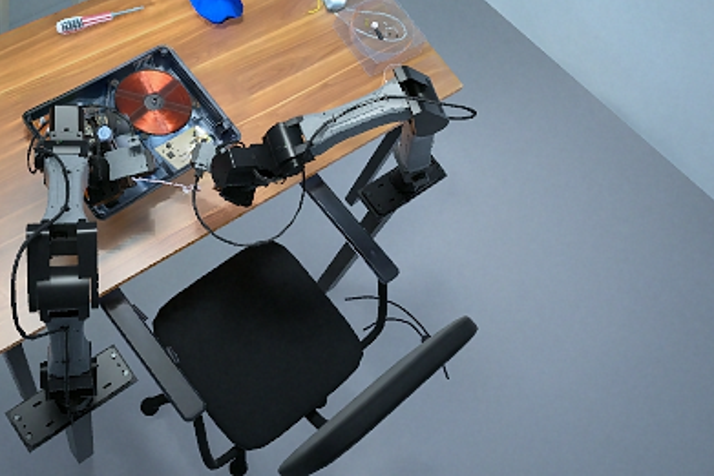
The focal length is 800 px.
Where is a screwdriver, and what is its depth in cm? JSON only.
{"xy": [106, 15], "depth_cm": 173.1}
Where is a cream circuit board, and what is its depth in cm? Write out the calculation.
Pixel: (185, 148)
Edges: (166, 159), (208, 132)
Apparent size = √((208 − 166)² + (159 − 132)²) = 50 px
Actual size ≈ 10.7 cm
Depth = focal length × actual size ÷ apparent size = 800 × 10.7 ÷ 50 = 171.2 cm
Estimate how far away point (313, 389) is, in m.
1.807
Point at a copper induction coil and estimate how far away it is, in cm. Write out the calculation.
Pixel: (154, 93)
Edges: (129, 74), (179, 131)
Apparent size = √((179 − 129)² + (131 − 74)²) = 76 px
Actual size ≈ 15.4 cm
Depth = focal length × actual size ÷ apparent size = 800 × 15.4 ÷ 76 = 162.1 cm
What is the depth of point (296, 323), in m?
1.858
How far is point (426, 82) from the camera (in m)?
1.384
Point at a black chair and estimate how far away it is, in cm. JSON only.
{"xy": [236, 360], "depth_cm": 178.4}
